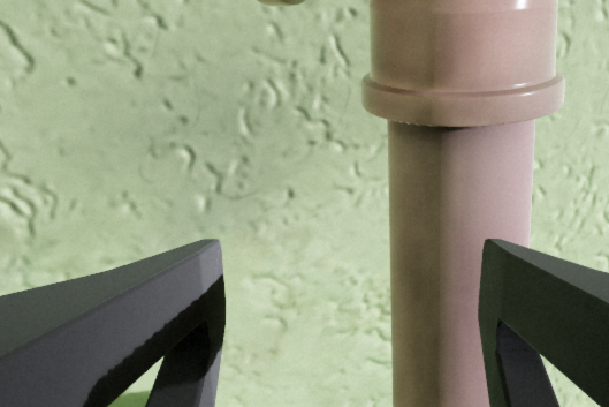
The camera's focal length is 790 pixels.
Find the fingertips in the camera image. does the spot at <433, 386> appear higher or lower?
In the camera image, the spot at <433, 386> appears lower than the fingertips.

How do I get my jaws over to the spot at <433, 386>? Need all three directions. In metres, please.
I'd say 0.015 m to the right, 0.030 m down and 0.010 m forward.

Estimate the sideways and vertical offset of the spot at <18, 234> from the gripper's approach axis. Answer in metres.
In the gripper's frame, pointing the fingers straight at the spot at <18, 234> calls for a shift of 0.135 m to the left and 0.084 m down.

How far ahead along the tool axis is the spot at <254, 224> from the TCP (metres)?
Looks like 0.214 m.

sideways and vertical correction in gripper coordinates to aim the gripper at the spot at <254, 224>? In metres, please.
To line the gripper up with the spot at <254, 224> in its own frame, it should move 0.044 m to the left and 0.099 m down.

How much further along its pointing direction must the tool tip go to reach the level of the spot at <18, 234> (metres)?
0.176 m or so.

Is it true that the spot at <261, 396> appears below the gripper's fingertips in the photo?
Yes.

